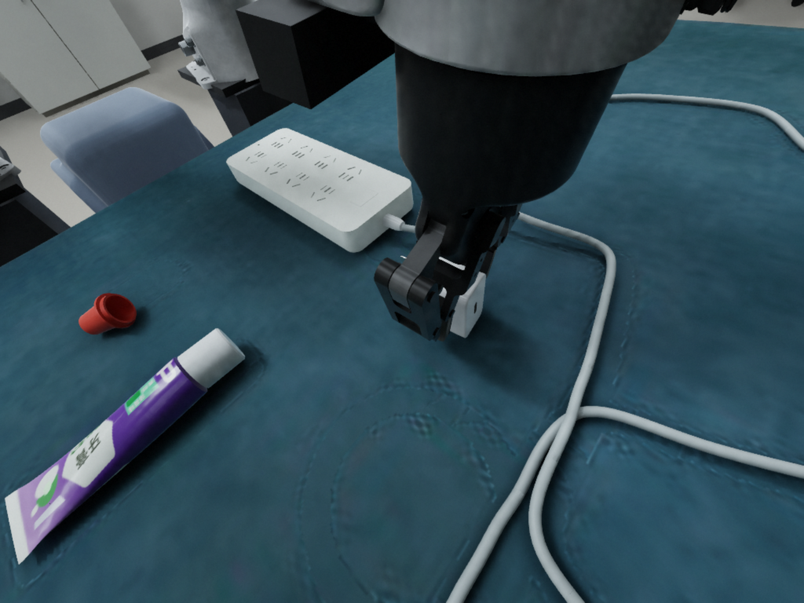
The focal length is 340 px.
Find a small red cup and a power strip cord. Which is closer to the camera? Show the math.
Small red cup: pixel (122, 315), depth ≈ 30.8 cm
Power strip cord: pixel (547, 437), depth ≈ 20.1 cm
Compare the depths: 20.1 < 30.8
Answer: power strip cord
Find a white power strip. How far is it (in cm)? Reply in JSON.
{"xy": [307, 186], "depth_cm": 35.1}
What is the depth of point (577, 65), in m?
0.080
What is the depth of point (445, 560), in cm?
17.8
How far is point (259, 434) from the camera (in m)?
0.231
